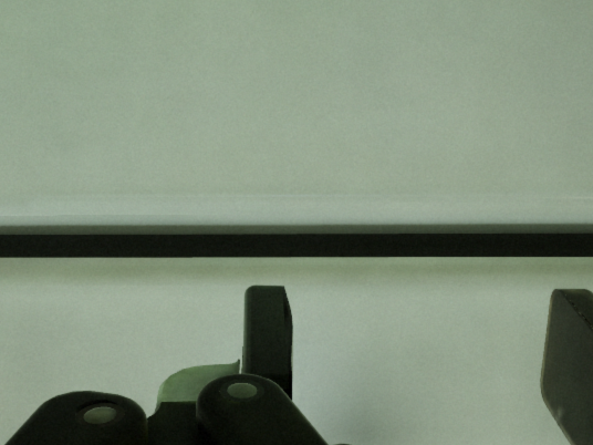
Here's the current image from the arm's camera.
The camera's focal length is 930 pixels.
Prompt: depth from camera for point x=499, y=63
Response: 11.2 inches

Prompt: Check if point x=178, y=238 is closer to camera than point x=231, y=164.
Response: no

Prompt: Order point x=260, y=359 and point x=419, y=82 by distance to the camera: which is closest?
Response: point x=260, y=359

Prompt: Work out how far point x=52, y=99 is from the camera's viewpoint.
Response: 11.2 inches

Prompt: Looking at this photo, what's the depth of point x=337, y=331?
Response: 10.9 inches

